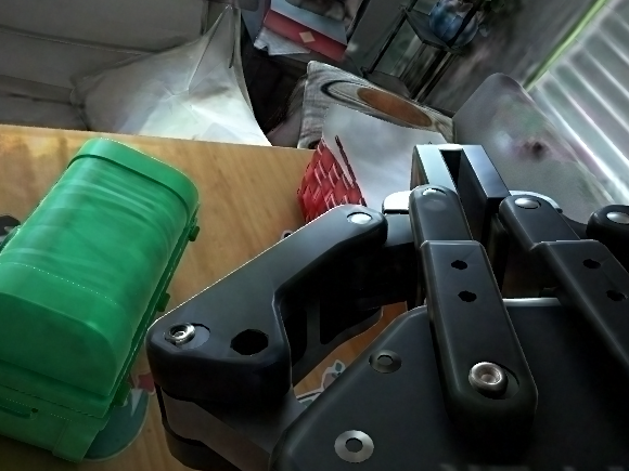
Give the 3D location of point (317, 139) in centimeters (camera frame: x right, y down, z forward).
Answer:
(0.7, -23.4, 134.4)

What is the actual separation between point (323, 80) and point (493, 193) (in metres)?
1.311

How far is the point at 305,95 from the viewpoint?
1.401m

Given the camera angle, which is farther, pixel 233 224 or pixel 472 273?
pixel 233 224

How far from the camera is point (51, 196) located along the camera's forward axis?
0.854 feet

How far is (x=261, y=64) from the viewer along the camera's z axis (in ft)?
5.186

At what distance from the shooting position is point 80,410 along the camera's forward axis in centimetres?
23.6

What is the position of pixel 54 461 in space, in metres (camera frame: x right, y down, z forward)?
(-0.127, 0.111, 0.276)

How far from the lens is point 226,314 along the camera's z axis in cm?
9.3

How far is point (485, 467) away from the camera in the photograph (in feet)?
0.228

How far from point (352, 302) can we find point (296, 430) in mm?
52

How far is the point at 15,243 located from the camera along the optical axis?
9.30 inches

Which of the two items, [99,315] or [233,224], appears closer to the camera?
[99,315]

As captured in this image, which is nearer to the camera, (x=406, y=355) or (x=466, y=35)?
(x=406, y=355)

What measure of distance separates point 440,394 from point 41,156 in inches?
15.30

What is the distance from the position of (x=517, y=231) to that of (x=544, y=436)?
52 mm

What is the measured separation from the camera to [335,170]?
42.6 cm
